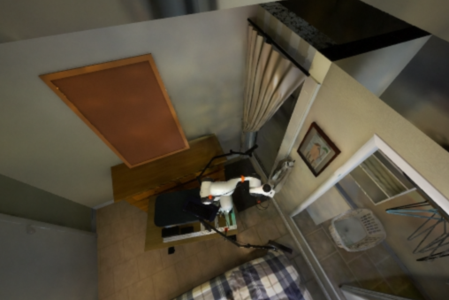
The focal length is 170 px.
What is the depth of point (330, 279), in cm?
196.7
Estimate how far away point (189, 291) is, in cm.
165.7
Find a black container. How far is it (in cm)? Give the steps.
Pixel: (174, 212)
Edge pixels: (174, 192), (180, 224)
Size in pixels = sqrt((180 - 174)**2 + (224 - 192)**2) = 33 px
Physical size ~ 35.9 cm
Distance = focal length * physical size / size in pixels = 170 * 35.9 / 33 = 184.9 cm
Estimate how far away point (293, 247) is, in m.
2.462
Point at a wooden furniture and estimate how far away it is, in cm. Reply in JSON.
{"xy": [168, 185], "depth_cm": 214.0}
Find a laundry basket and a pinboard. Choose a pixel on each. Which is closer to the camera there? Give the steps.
Laundry basket: at (346, 233), depth ~ 222.3 cm
Pinboard: at (106, 89), depth ~ 140.0 cm
Compare the depths: 140.0 < 222.3
Closer: pinboard
